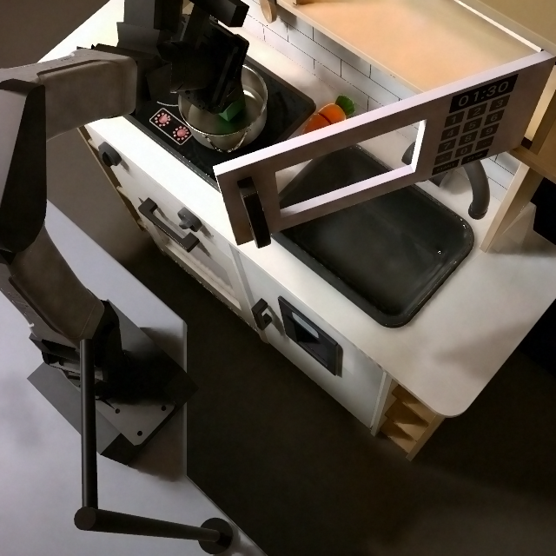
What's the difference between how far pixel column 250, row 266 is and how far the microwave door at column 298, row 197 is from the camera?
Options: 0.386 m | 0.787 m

0.386 m

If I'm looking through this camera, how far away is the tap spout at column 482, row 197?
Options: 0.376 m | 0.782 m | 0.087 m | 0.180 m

0.782 m

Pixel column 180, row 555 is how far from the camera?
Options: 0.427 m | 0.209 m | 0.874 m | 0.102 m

0.874 m

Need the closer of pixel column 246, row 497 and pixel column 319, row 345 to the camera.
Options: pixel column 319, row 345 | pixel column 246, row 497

pixel column 319, row 345

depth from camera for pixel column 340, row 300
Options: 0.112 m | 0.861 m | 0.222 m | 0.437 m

0.861 m

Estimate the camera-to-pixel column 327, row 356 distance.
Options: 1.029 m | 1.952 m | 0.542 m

1.029 m

